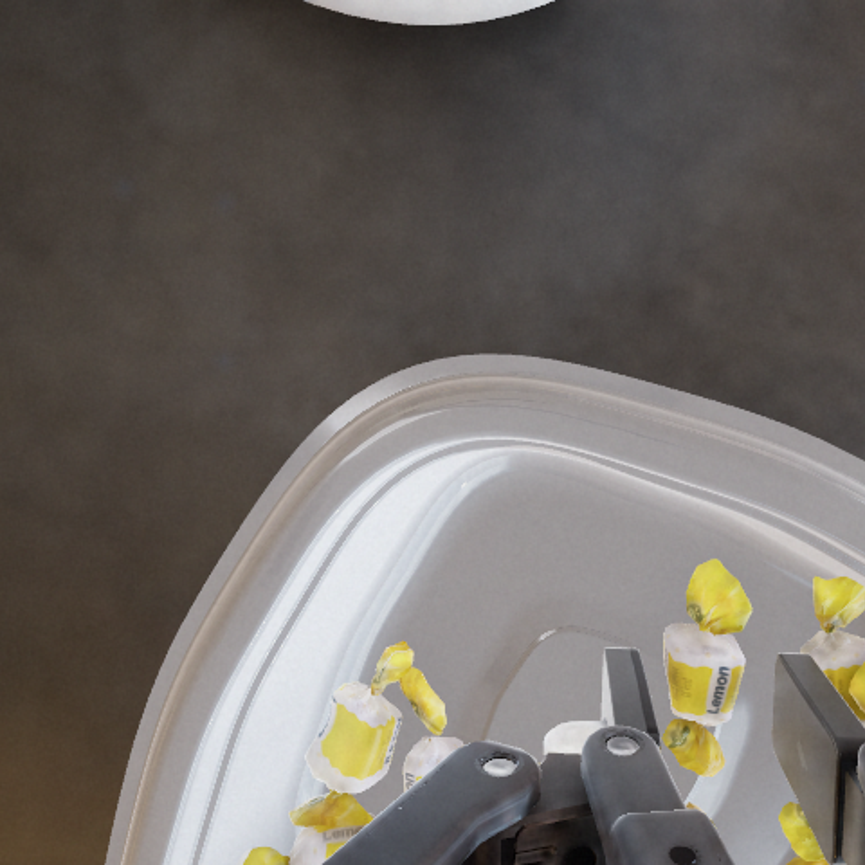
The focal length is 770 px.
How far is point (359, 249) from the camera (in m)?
0.179
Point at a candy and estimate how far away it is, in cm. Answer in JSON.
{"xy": [359, 764], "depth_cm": 17.6}
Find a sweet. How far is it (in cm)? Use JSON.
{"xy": [718, 664], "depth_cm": 17.8}
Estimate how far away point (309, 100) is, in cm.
17.6
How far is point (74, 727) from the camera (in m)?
0.197
